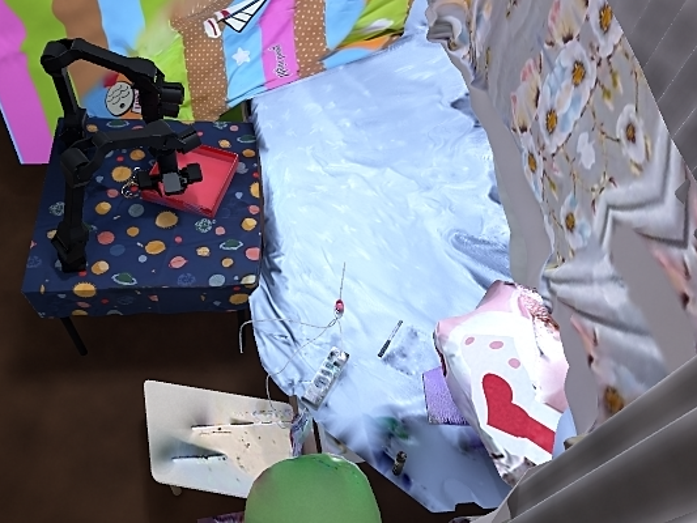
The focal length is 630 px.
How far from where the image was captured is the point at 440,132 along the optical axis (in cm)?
215.3

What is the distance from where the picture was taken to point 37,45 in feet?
6.66

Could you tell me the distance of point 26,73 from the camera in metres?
2.08

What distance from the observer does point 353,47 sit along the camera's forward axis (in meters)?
2.33

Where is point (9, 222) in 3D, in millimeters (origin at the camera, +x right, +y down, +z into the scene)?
(-1356, -155, 2485)

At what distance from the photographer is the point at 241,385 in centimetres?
223.4

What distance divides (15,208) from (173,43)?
101.1cm

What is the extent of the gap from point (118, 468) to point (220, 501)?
0.35 m

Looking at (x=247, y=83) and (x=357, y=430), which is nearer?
(x=357, y=430)

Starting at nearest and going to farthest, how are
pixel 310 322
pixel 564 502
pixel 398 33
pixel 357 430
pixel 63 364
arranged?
pixel 564 502 < pixel 357 430 < pixel 310 322 < pixel 63 364 < pixel 398 33

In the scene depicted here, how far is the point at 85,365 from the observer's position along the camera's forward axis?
2203 mm

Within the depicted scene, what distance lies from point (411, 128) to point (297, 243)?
630 millimetres

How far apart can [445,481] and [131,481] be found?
41.19 inches

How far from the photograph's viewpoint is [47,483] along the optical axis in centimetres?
197.8

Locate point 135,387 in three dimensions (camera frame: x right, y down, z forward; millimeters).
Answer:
(-744, 441, 2181)

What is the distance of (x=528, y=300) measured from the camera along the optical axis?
1.71 meters

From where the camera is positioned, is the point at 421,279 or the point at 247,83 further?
the point at 247,83
